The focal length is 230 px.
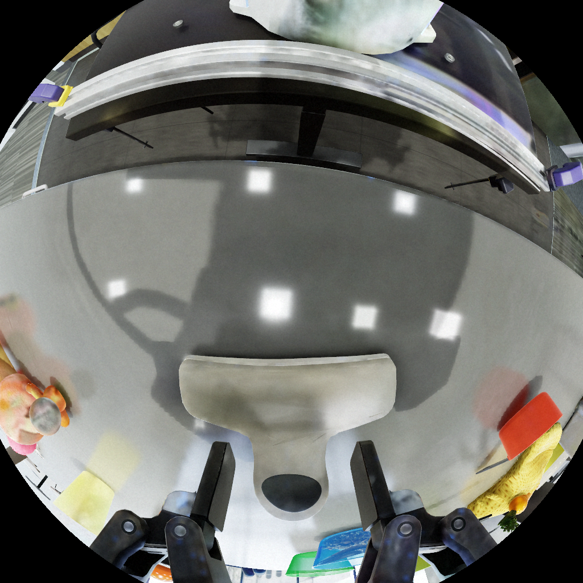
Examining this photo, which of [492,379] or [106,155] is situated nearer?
[492,379]

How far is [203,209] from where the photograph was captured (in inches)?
2.96

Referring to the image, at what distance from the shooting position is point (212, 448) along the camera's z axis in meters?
0.07

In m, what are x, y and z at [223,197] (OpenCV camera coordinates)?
(-0.025, -0.034, 0.074)

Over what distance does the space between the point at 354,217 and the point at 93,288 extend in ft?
0.41

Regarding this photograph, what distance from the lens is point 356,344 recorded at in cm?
8.8

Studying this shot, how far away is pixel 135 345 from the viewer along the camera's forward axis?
8.9 centimetres

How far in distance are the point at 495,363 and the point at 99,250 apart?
22.7 cm

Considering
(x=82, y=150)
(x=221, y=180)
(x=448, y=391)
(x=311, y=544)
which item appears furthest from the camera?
(x=82, y=150)

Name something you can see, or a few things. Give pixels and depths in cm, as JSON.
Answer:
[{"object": "red measuring cup", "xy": [501, 434], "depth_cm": 10.2}]

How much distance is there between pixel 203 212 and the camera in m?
0.07

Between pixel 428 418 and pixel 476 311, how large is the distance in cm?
6.9

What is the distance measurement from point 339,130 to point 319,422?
1120 mm

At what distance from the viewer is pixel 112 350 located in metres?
0.09

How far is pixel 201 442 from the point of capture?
0.10 metres

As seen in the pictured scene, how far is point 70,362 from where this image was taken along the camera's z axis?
9.4 centimetres

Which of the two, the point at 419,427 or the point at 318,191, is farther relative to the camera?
the point at 419,427

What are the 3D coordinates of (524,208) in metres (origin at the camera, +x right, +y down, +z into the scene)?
(1.631, -0.579, 0.883)
